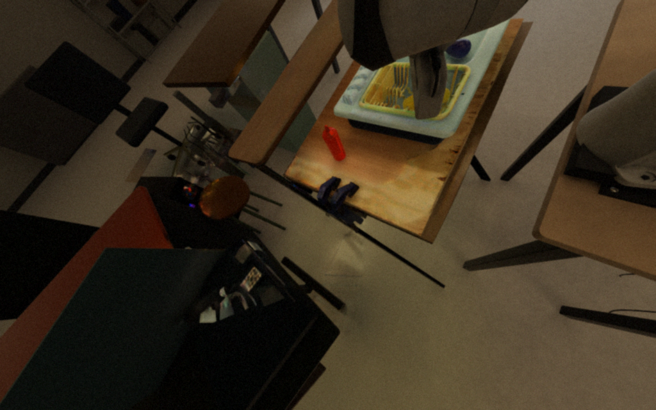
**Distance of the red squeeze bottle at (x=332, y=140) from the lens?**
41.7 centimetres

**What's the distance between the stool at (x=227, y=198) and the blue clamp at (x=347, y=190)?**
84.8 centimetres

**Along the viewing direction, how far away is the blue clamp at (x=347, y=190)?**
41.7 centimetres

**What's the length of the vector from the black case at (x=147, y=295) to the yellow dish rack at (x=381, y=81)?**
69.5 centimetres

